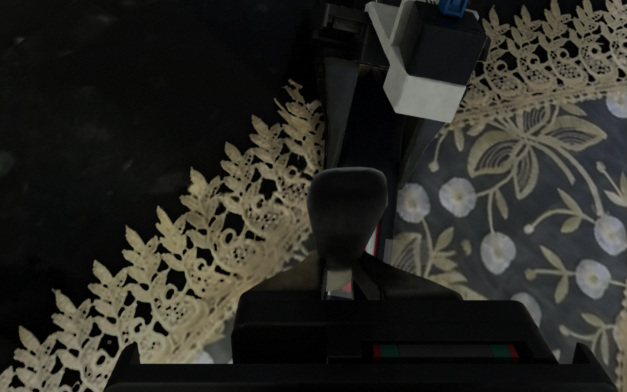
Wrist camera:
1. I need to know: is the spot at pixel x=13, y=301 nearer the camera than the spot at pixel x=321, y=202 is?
nope
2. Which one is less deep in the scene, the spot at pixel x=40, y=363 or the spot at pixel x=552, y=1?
spot at pixel x=40, y=363
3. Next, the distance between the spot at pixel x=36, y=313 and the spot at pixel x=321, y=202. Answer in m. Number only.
0.275
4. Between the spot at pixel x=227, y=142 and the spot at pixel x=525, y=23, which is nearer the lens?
spot at pixel x=227, y=142
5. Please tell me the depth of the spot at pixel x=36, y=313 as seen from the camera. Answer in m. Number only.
0.339
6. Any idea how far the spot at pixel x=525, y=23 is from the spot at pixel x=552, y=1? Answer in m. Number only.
0.031
